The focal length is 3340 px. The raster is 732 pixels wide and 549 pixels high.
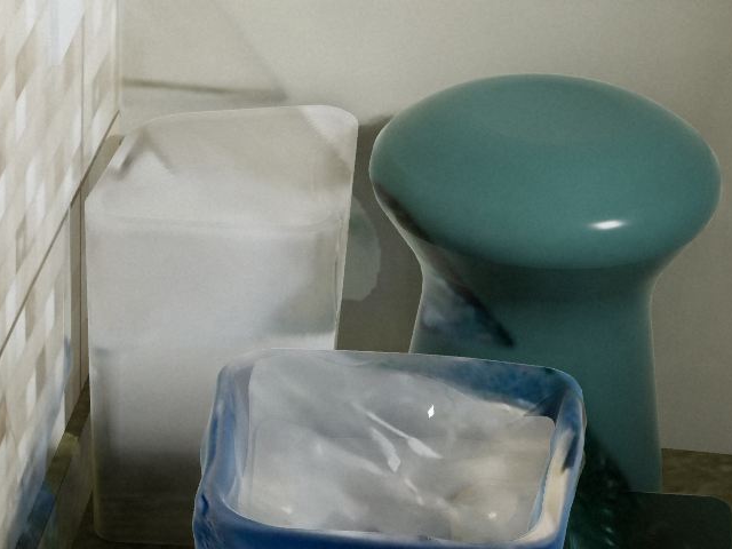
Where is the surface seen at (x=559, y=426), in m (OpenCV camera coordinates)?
(0.116, 0.091, 2.003)

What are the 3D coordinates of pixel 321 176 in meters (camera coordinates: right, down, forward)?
(-0.029, -0.065, 2.229)

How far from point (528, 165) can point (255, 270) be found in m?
0.197

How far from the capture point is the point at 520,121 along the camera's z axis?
7.065ft

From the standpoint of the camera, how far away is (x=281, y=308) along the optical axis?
2.182m

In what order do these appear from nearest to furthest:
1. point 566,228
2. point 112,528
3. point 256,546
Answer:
point 256,546 < point 566,228 < point 112,528

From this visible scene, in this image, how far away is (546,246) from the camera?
2.085 metres

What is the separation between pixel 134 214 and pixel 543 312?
0.274 metres

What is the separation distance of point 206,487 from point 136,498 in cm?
36.7

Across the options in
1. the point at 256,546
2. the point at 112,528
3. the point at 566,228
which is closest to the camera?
the point at 256,546

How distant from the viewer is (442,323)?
2.191 metres

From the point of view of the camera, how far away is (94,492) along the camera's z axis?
7.444 ft

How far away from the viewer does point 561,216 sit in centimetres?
208.5

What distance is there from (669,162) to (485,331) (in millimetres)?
162

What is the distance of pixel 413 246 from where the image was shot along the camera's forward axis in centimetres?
215.7

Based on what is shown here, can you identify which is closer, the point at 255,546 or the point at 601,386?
the point at 255,546

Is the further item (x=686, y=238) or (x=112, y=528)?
(x=112, y=528)

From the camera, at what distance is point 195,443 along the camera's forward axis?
223.4 cm

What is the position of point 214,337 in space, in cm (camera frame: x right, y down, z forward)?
(-10.0, 4.2, 219.4)

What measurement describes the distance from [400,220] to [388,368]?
0.423 ft

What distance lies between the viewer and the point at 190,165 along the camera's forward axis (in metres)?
2.240

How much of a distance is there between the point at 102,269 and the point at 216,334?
8.7 centimetres
